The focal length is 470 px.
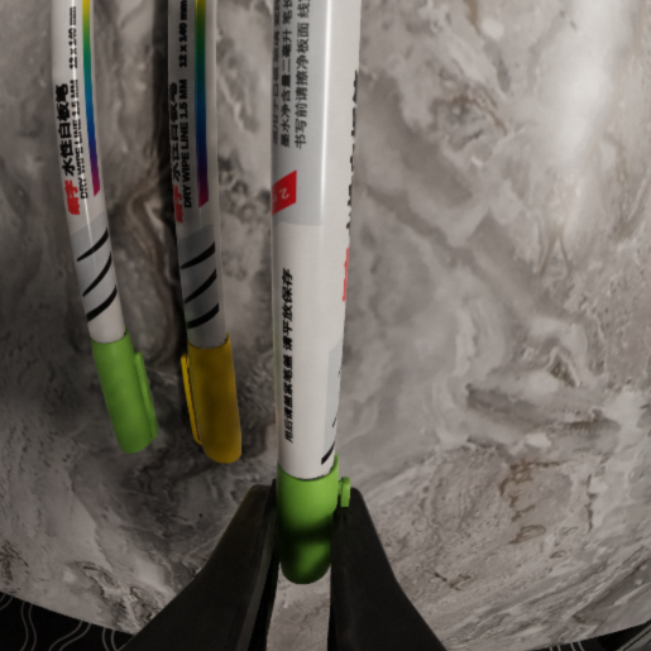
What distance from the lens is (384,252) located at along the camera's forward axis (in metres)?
0.110

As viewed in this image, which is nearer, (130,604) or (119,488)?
(119,488)

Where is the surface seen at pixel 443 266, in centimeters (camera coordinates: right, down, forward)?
(2.9, -1.4, 11.1)

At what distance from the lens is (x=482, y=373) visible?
0.128 meters

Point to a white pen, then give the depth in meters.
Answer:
[300, 151], 0.049 meters

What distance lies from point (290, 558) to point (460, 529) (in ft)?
0.338

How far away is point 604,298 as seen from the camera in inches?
4.53

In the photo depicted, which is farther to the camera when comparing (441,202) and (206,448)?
(206,448)

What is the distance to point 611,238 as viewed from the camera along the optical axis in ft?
0.347

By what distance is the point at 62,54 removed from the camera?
7.6 centimetres

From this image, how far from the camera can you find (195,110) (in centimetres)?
8.4

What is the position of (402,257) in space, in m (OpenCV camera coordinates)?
(0.019, -0.016, 0.110)

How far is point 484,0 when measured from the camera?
0.078 meters

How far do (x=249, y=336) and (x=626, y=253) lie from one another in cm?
10.5

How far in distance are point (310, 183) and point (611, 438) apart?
0.498 ft

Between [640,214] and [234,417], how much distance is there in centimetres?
12.4

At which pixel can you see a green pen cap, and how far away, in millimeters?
(296, 507), 81 millimeters

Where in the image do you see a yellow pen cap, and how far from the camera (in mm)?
(223, 439), 127 mm

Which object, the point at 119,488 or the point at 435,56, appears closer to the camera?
the point at 435,56

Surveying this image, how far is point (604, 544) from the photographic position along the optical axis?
0.605ft
